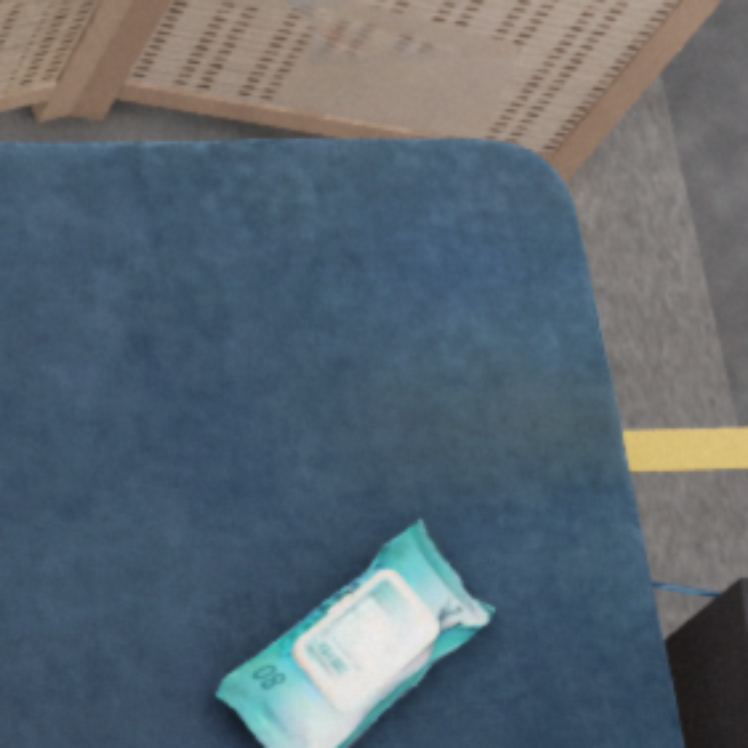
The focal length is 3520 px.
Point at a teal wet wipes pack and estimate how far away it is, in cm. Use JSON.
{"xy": [392, 645], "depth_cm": 247.7}
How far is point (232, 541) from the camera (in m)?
2.512
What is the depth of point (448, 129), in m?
3.452
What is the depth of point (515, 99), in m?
3.401
